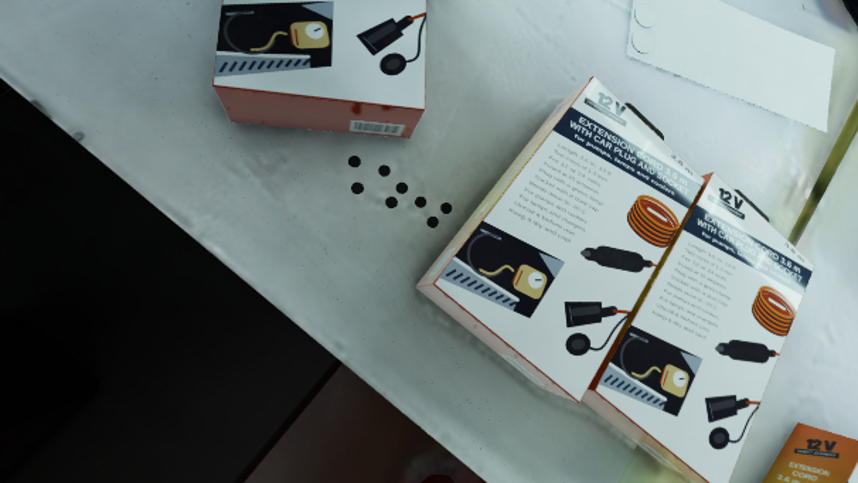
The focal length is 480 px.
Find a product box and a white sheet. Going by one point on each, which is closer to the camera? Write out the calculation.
Product box: at (700, 337), depth ~ 28.6 cm
White sheet: at (728, 65), depth ~ 41.2 cm
Depths: 28.6 < 41.2
Closer to the camera: product box
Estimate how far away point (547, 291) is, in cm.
25.9
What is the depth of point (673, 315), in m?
0.283
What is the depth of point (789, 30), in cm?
45.2
